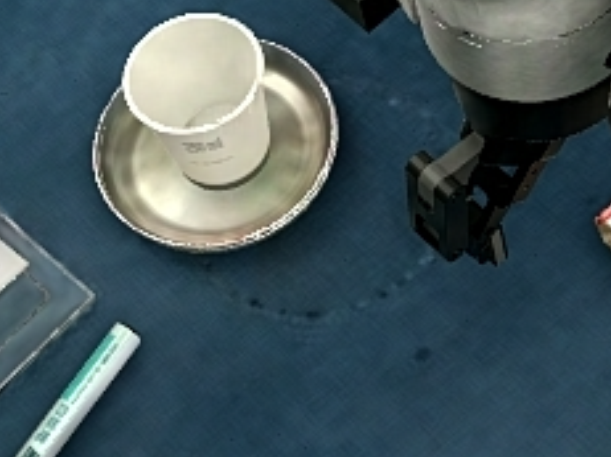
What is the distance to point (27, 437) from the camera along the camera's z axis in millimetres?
961

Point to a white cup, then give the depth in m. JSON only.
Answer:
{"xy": [218, 104], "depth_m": 1.019}

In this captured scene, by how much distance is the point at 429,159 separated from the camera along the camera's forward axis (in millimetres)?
768

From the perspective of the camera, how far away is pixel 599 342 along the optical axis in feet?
3.043

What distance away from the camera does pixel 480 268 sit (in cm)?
95.8

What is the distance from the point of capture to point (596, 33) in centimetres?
67.0

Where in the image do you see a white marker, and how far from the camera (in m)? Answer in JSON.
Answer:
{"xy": [117, 339], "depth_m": 0.959}

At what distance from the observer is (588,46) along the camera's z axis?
2.213ft

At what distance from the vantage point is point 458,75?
2.319 ft
